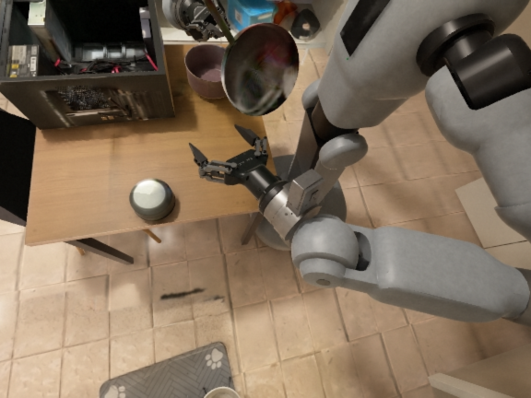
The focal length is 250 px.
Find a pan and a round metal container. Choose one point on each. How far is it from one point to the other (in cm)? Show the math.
Pan: at (252, 78), depth ≈ 60.6 cm
Round metal container: at (160, 199), depth ≈ 70.2 cm
Offset in the image plane ≈ 39.2 cm
Depth offset = 70.2 - 60.6 = 9.6 cm
Distance = √(offset in the image plane² + depth offset²) = √(39.2² + 9.6²) = 40.4 cm
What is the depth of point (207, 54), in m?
0.941
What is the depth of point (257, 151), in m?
0.440
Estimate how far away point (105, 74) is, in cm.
67.6
